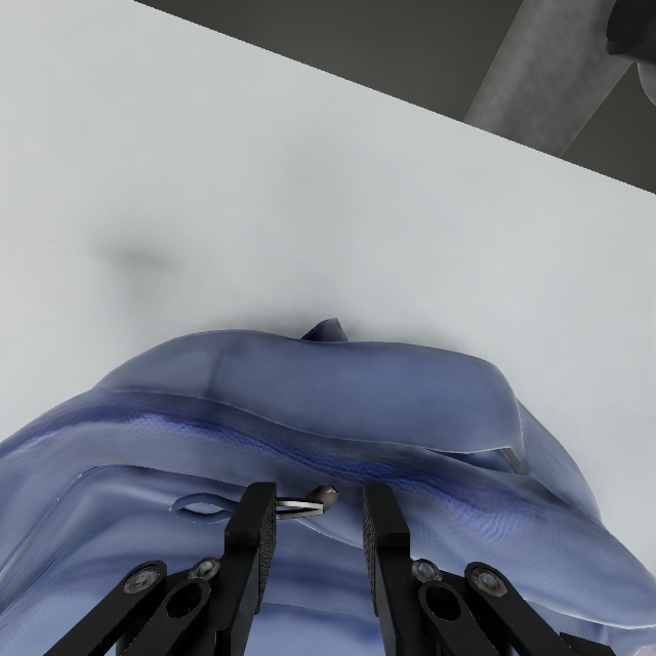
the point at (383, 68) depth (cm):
98.6
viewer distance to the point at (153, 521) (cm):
9.7
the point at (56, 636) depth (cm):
8.6
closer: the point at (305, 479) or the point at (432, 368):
point at (305, 479)
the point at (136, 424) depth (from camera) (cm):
8.1
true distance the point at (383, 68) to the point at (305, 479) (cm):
144.3
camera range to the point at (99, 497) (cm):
9.6
